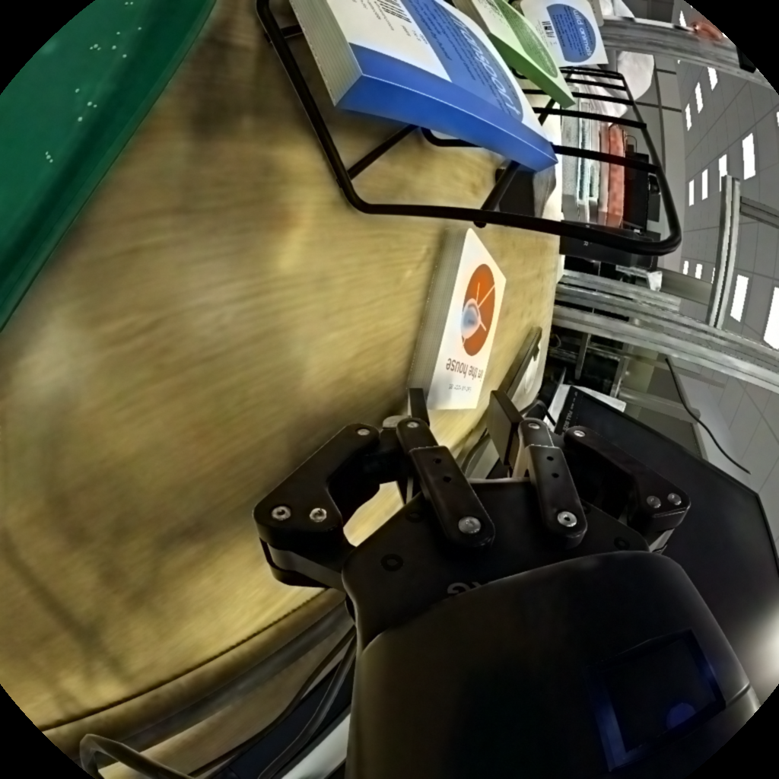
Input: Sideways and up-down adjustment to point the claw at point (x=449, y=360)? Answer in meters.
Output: 0.003 m to the left, 0.019 m up.
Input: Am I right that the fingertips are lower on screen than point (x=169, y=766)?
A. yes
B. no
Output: B
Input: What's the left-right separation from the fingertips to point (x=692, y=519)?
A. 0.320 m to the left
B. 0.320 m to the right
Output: B
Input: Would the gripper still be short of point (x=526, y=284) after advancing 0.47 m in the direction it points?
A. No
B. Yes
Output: A
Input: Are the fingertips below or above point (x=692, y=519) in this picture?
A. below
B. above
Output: B
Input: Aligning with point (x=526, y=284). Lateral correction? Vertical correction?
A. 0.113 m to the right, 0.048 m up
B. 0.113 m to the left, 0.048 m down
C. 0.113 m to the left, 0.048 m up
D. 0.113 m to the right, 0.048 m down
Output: A
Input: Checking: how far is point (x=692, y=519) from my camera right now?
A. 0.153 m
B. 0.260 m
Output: B
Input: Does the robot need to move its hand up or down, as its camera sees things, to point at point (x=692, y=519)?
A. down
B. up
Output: A
